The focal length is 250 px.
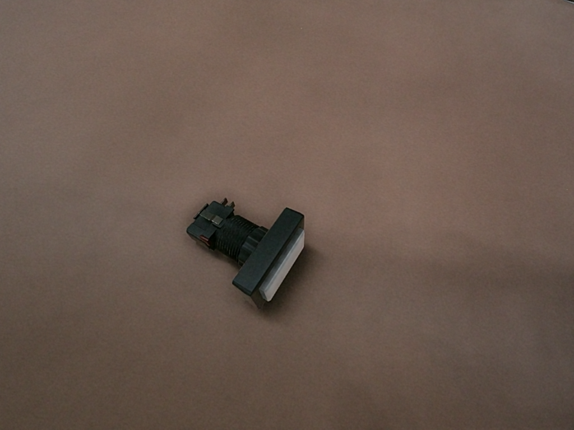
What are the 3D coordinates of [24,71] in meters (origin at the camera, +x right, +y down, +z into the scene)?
(-0.218, -0.119, 0.206)

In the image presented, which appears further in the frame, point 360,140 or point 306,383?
point 360,140

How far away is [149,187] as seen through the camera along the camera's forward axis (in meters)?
0.17

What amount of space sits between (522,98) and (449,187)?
169 mm

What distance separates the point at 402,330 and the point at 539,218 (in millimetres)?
151

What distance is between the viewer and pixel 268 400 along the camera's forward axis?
0.12 meters

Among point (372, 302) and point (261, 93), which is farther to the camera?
point (261, 93)

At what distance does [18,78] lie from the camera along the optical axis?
0.663 feet

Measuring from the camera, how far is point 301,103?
22.3cm

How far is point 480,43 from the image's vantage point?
0.997 ft

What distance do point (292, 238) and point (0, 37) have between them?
32.4 cm

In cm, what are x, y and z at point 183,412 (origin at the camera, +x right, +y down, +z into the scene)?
(-4.9, 9.4, 11.8)

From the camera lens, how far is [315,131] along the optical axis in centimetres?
20.9

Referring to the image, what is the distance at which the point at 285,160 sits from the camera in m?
0.19

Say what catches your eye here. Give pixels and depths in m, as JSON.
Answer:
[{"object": "black plastic component", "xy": [226, 232], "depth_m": 0.136}]

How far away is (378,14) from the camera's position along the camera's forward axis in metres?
0.31

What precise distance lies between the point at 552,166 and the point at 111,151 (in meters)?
0.36

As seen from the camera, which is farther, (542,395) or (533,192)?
(533,192)
